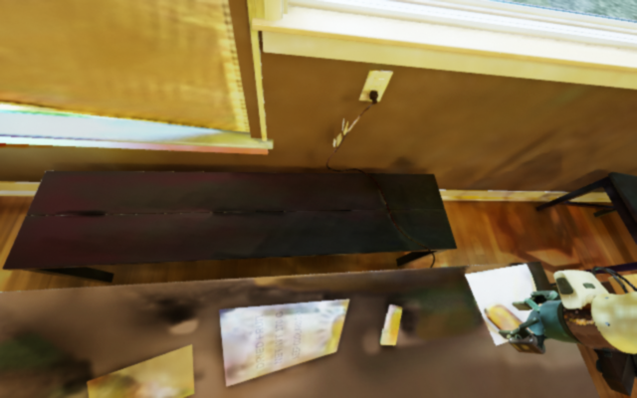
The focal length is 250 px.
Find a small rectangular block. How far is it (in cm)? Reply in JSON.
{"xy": [388, 332], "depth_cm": 55.6}
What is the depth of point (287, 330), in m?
0.508
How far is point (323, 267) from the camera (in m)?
1.337
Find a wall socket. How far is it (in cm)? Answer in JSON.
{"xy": [376, 83], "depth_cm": 77.9}
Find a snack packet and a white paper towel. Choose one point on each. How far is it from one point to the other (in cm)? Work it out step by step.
Snack packet: pixel (267, 347), depth ≈ 49.3 cm
White paper towel: pixel (508, 279), depth ≈ 65.7 cm
Gap in the image plane ≈ 61.7 cm
Depth gap = 65.7 - 49.3 = 16.4 cm
Distance = √(gap in the image plane² + depth gap²) = √(61.7² + 16.4²) = 63.8 cm
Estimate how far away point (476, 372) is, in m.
0.555
